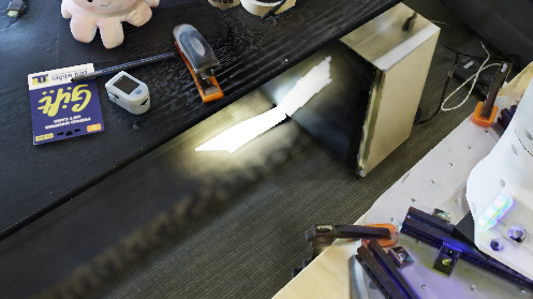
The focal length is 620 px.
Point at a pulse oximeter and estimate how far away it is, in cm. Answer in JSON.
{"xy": [120, 88], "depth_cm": 87.5}
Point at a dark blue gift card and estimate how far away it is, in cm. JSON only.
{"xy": [55, 117], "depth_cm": 87.4}
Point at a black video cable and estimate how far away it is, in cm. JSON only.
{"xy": [17, 9], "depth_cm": 99.8}
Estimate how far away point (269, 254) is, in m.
1.542
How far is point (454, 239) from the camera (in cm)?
72.7
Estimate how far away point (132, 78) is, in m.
0.888
